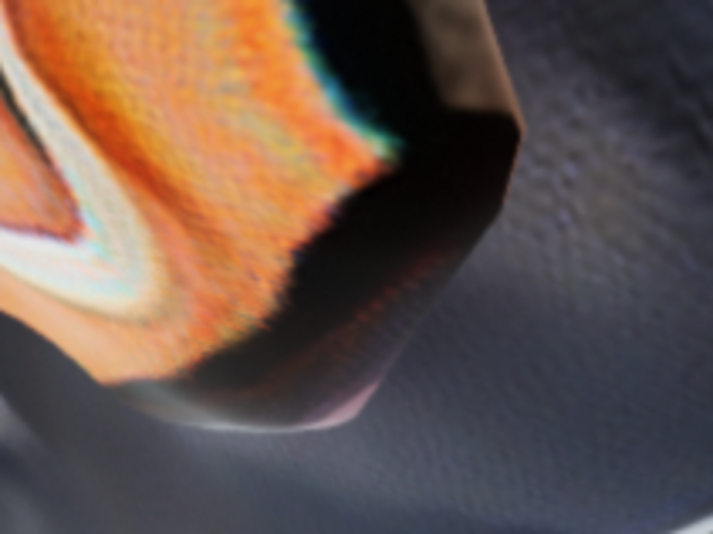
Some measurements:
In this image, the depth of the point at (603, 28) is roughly nine centimetres.
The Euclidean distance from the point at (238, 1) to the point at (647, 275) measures four centimetres.
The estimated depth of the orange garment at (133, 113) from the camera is seven centimetres.
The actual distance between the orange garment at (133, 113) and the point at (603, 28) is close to four centimetres.
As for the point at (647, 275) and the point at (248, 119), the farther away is the point at (647, 275).
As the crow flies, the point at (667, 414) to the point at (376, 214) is four centimetres.
